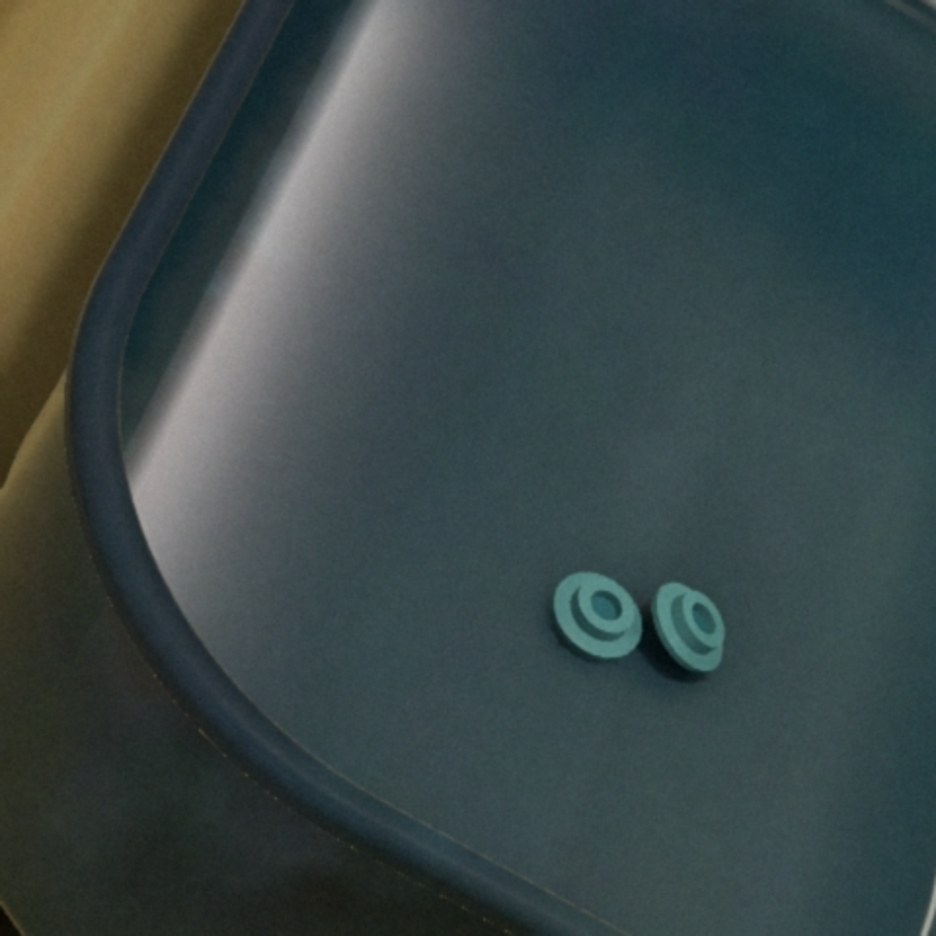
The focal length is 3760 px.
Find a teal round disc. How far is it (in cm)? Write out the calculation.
Location: (687, 636)
Opposite edges: (668, 583), (711, 669)
Span in the image = sqrt((711 - 668)^2 + (669 - 583)^2) = 96 px
True span ≈ 1.1 cm
Depth = focal length * true span / span in the image = 3760 * 1.1 / 96 = 43.1 cm
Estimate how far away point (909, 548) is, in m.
0.475
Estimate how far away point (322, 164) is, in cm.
46.4
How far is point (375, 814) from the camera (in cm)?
34.2
